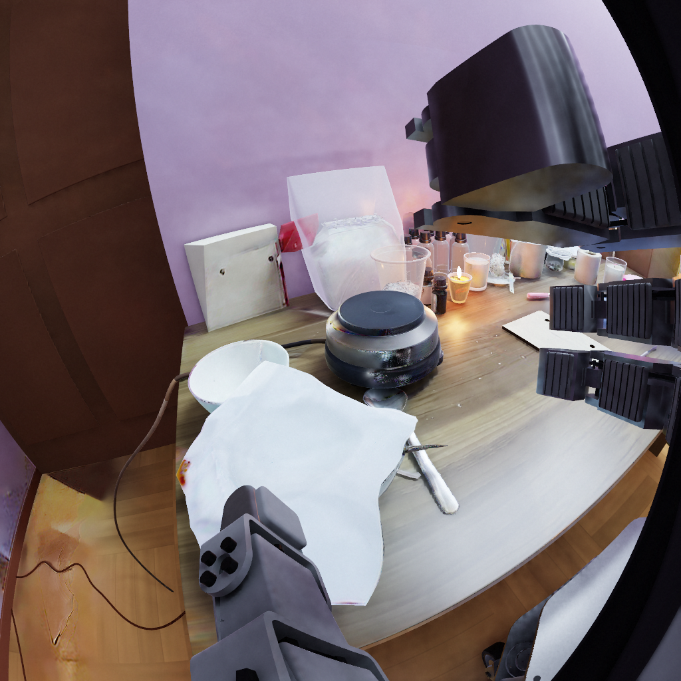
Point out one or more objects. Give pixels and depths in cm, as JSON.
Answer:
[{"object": "hollow cylinder", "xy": [590, 262], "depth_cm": 57.1}, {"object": "metal spoon", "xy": [449, 503], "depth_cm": 25.4}, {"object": "white box", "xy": [243, 262], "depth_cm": 54.6}, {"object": "electric hot plate", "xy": [370, 329], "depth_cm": 36.1}]

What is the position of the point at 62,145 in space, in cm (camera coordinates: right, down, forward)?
(-86.7, -60.8, 66.6)

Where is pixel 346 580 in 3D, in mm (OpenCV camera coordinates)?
(3, 132, 153)

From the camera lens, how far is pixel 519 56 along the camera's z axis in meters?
0.029

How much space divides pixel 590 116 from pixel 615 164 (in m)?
0.050

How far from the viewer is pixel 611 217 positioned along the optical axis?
0.221 feet

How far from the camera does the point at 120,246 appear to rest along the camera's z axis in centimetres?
90.2

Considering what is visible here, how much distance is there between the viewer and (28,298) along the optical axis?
0.823 metres

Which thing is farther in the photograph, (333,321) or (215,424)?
(333,321)

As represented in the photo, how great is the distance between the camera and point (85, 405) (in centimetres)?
108.2

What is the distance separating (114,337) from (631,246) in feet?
4.299

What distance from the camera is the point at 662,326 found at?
0.083 meters

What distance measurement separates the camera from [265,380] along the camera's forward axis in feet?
1.080

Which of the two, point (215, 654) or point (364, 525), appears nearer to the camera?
point (215, 654)

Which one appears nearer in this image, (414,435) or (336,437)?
(336,437)

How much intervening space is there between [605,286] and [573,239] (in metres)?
0.082

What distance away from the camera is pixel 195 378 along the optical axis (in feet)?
1.206

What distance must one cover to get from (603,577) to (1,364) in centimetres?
191.4
